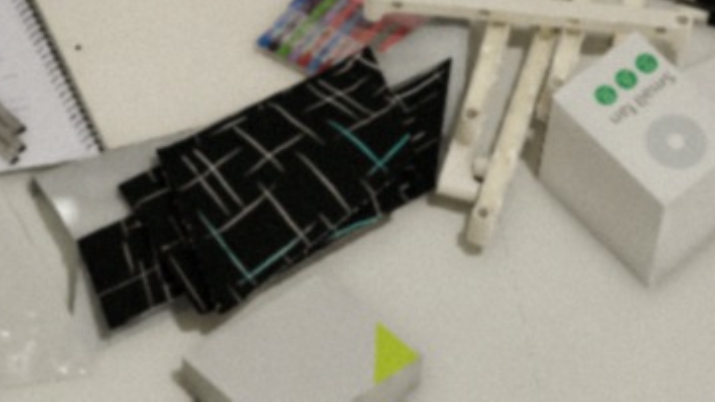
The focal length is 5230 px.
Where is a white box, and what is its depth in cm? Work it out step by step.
Pixel: (628, 173)
Edges: (578, 221), (702, 95)
Apparent span = sqrt((702 - 578)^2 + (221 - 95)^2) = 177 px
Actual span ≈ 14.4 cm
Depth = focal length * actual span / apparent span = 5230 * 14.4 / 177 = 425.5 cm
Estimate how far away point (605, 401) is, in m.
4.055
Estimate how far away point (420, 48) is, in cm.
425.2
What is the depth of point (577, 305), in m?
4.116
